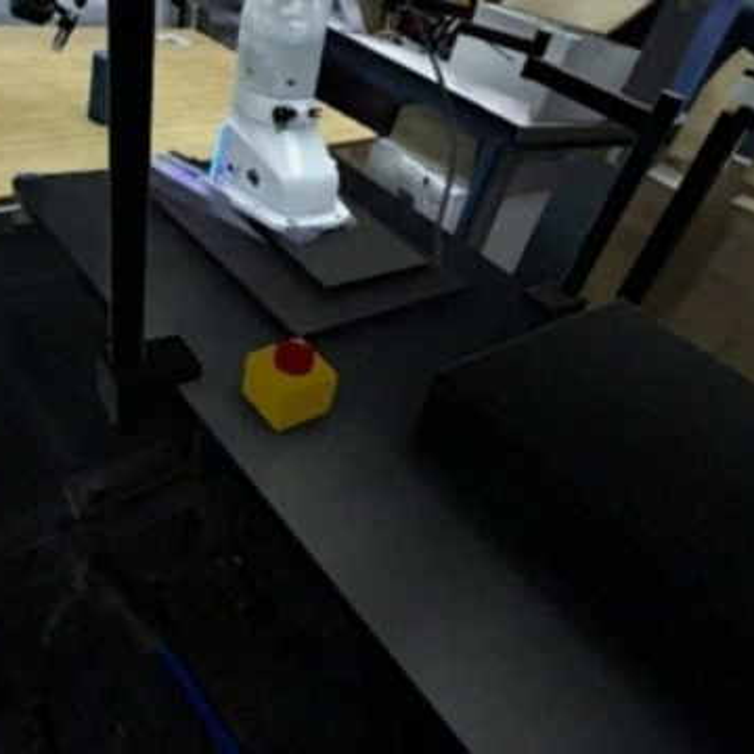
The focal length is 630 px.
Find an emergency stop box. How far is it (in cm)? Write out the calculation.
Position in the image: (306, 378)
Edges: (260, 349), (317, 414)
Size in the image = √((317 - 260)² + (414 - 349)²) = 86 px
Actual size ≈ 8.8 cm
Depth = focal length · actual size / size in the image = 630 · 8.8 / 86 = 64.5 cm
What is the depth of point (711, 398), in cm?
67.3
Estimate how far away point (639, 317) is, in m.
0.78
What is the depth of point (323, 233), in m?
0.88
